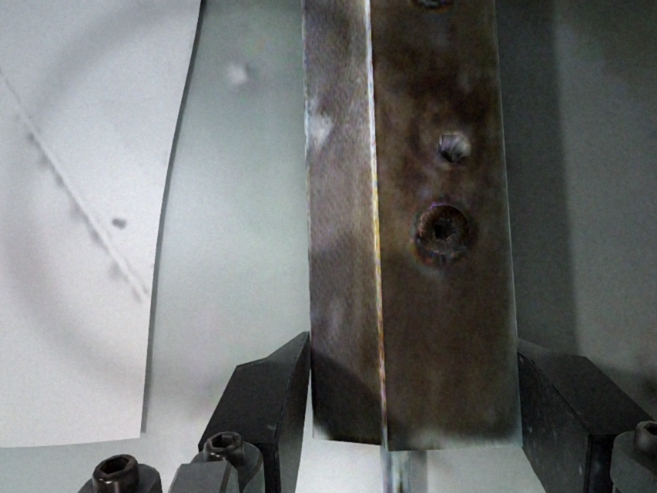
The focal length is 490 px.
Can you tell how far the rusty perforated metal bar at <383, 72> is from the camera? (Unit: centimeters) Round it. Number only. 11
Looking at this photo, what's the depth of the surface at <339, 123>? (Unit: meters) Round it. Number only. 0.12
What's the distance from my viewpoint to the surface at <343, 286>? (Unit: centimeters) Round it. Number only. 11
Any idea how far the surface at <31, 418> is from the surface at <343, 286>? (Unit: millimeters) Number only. 121
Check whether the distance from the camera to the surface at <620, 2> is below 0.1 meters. No.
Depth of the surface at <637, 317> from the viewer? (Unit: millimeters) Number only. 136
